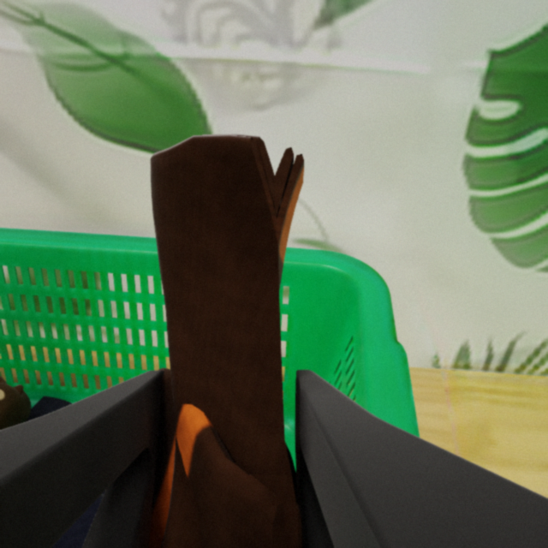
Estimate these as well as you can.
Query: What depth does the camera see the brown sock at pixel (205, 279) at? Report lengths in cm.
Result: About 7.8 cm.
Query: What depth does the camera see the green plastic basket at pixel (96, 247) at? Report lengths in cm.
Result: About 28.9 cm.
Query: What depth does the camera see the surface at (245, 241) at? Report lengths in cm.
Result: About 7.5 cm.
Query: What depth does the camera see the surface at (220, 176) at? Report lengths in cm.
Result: About 7.4 cm.
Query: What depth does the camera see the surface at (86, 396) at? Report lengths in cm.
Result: About 33.1 cm.
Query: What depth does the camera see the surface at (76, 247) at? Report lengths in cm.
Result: About 28.9 cm.
